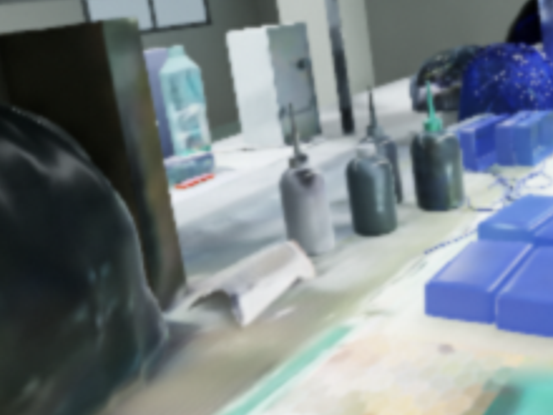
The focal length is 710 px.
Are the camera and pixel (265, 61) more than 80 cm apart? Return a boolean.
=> True
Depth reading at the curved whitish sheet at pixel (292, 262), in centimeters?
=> 86.9 cm.
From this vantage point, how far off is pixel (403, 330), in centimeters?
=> 69.8 cm.
